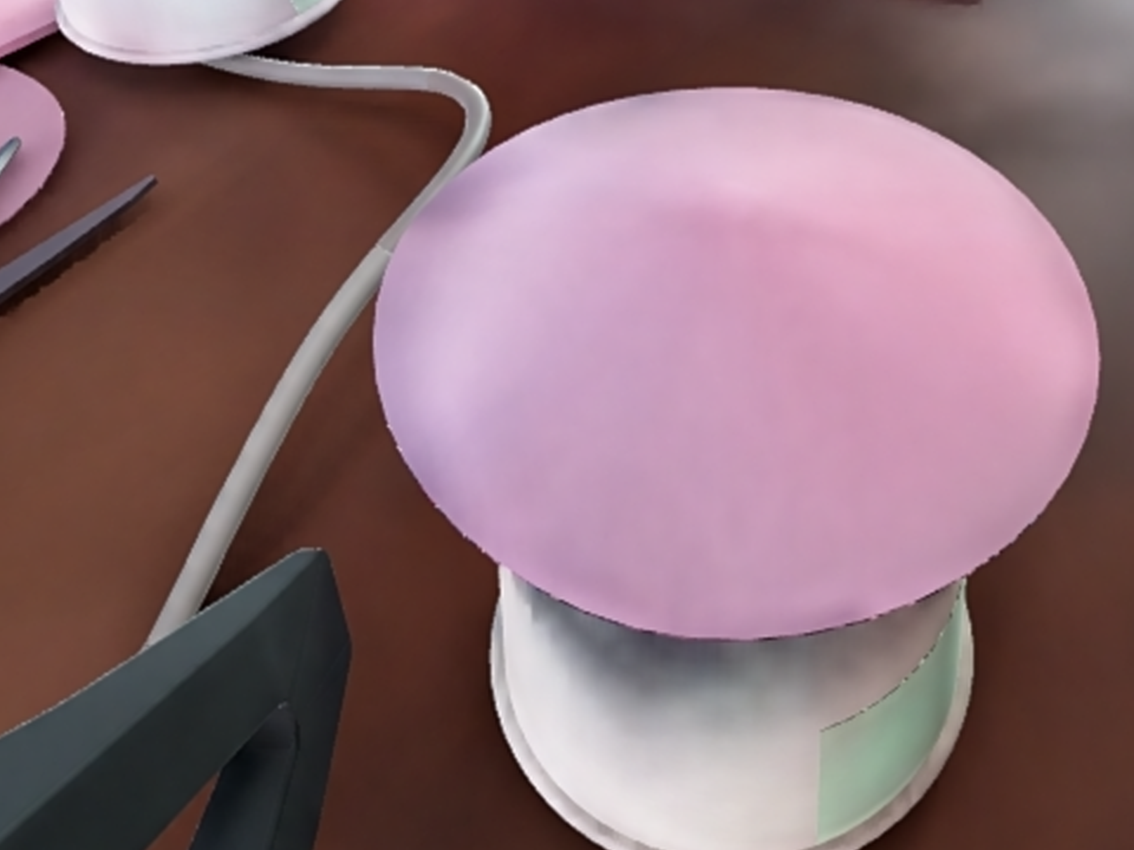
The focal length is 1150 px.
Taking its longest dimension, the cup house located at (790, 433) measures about 3.9 in.
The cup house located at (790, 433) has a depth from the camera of 4.0 in.
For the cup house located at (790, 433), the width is 2.5 in.
